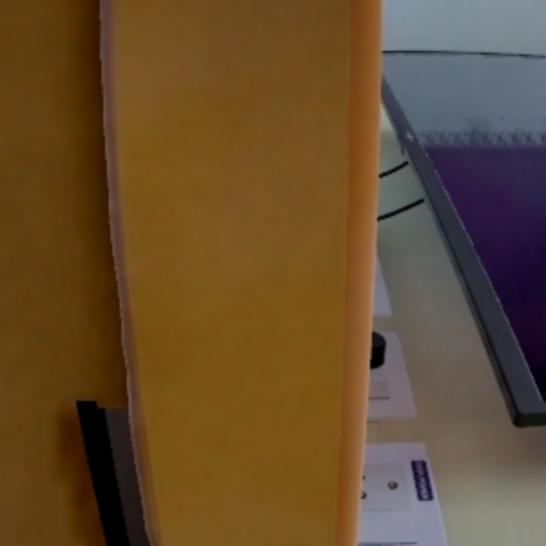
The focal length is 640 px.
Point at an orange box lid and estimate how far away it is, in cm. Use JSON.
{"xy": [211, 343], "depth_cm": 8.5}
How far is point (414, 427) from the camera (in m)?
0.501
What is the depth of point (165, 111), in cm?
7.2
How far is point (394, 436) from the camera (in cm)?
49.3
